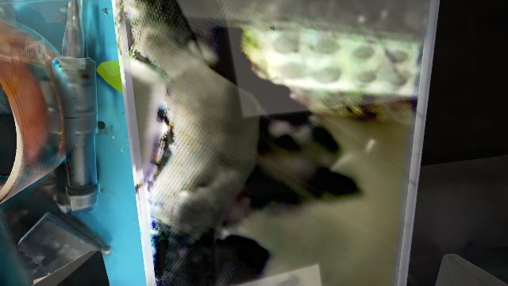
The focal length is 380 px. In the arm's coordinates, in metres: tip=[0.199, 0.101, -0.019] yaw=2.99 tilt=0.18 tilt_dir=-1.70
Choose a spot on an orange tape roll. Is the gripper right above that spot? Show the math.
Orange tape roll: at (22, 85)
Where the gripper would land: (269, 253)
Offset right in the image ≈ -0.096 m
Offset up in the image ≈ 0.044 m
Image right, in the arm's axes = (cos(yaw), sin(yaw)) = (cos(2.99), sin(2.99)) = (-0.989, 0.151)
Image up, in the arm's axes = (-sin(yaw), cos(yaw)) = (-0.151, -0.989)
Move = offset right × image right + offset up × image up = -0.096 × (-0.989, 0.151) + 0.044 × (-0.151, -0.989) = (0.088, -0.058) m
New position = tip + move = (0.199, 0.101) + (0.088, -0.058) = (0.287, 0.043) m
Length of the move = √(0.088² + (-0.058)²) = 0.105 m
Lined up (within 0.02 m)? 0.105 ≥ 0.02, so no
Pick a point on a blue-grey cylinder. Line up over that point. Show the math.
Blue-grey cylinder: at (81, 140)
Where the gripper would land: (269, 253)
Offset right in the image ≈ -0.088 m
Offset up in the image ≈ 0.015 m
Image right, in the arm's axes = (cos(yaw), sin(yaw)) = (cos(2.99), sin(2.99)) = (-0.989, 0.151)
Image up, in the arm's axes = (-sin(yaw), cos(yaw)) = (-0.151, -0.989)
Move = offset right × image right + offset up × image up = -0.088 × (-0.989, 0.151) + 0.015 × (-0.151, -0.989) = (0.085, -0.028) m
New position = tip + move = (0.199, 0.101) + (0.085, -0.028) = (0.284, 0.073) m
Length of the move = √(0.085² + (-0.028)²) = 0.089 m
Lined up to begin with (within 0.02 m)? 0.089 ≥ 0.02, so no
